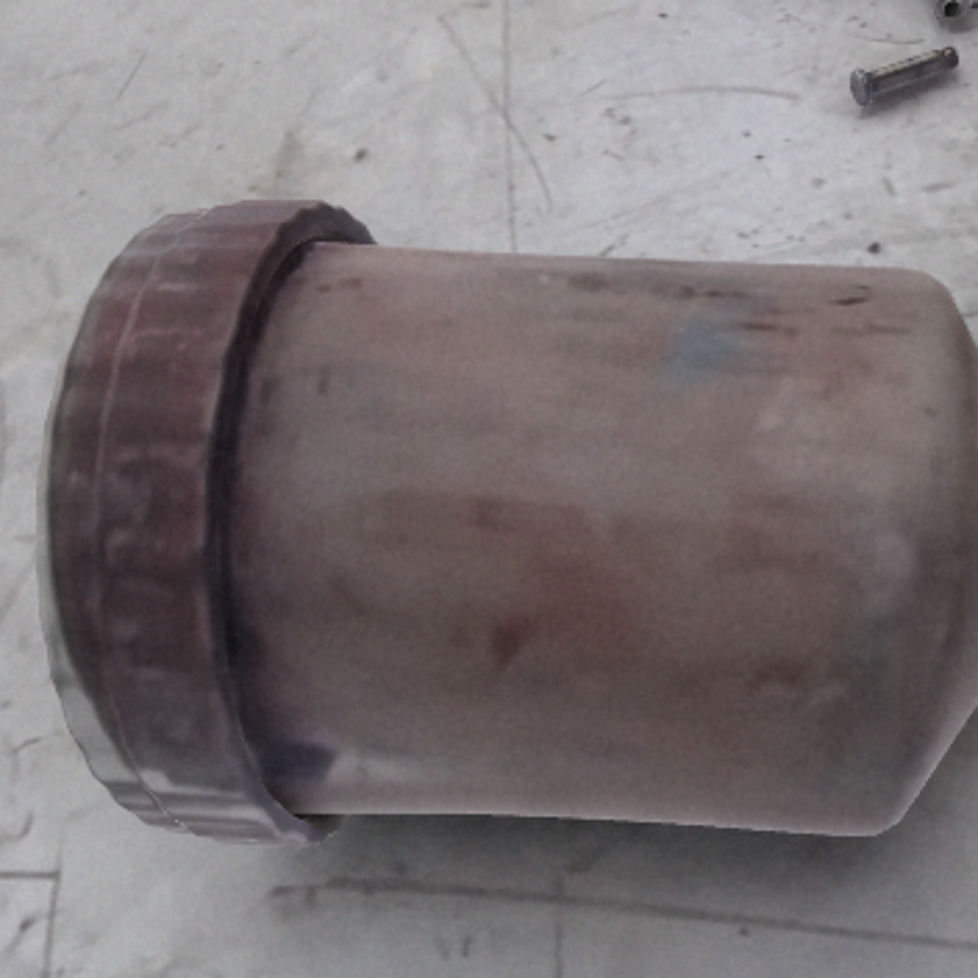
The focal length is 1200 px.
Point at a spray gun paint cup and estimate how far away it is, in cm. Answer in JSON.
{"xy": [659, 437], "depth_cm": 14.2}
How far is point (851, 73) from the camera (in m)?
0.283
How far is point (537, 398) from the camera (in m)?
0.144
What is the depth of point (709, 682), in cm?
14.4
